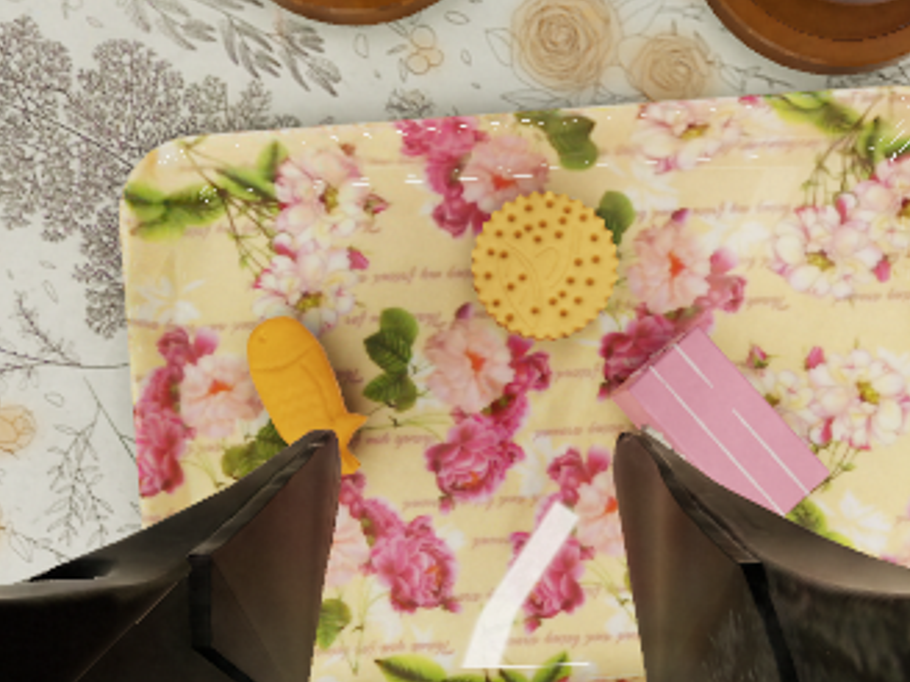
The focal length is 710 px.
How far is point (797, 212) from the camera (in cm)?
26.0
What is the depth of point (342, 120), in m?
0.261
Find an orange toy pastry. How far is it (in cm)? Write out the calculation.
Location: (292, 378)
Endpoints: (260, 324), (352, 473)
Size in the image = √((352 − 260)² + (473 − 324)²) = 175 px
Actual size ≈ 6.0 cm
Distance = focal length × actual size ÷ size in the image = 710 × 6.0 ÷ 175 = 24.3 cm
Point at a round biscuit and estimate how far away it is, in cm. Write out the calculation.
Location: (517, 267)
Endpoints: (545, 194), (545, 341)
Size in the image = 341 − 194 = 147 px
Actual size ≈ 5.2 cm
Distance = focal length × actual size ÷ size in the image = 710 × 5.2 ÷ 147 = 25.1 cm
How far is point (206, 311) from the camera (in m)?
0.258
